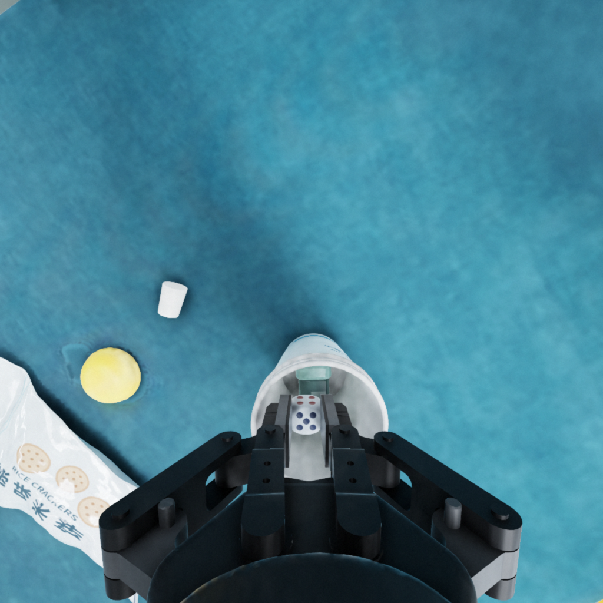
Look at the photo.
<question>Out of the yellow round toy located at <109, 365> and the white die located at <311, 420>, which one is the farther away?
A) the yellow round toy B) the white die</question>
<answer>A</answer>
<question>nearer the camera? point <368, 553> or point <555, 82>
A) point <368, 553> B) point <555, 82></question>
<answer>A</answer>
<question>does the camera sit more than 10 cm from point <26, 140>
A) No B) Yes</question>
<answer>B</answer>
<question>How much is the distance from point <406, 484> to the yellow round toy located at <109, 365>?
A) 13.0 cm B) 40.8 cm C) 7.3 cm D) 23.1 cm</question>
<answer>D</answer>
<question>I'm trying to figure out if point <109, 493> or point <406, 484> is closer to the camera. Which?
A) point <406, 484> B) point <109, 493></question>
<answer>A</answer>
